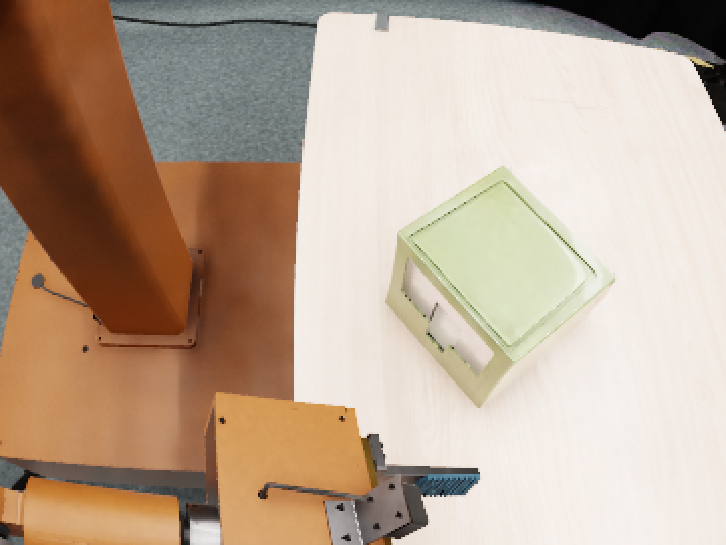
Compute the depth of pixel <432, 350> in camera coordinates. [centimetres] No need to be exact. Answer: 53 centimetres
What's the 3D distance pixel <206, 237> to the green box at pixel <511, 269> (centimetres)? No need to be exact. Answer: 68 centimetres
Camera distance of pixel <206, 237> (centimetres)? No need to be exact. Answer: 100 centimetres
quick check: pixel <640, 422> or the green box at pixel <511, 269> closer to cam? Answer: the green box at pixel <511, 269>
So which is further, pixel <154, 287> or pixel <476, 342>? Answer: pixel <154, 287>
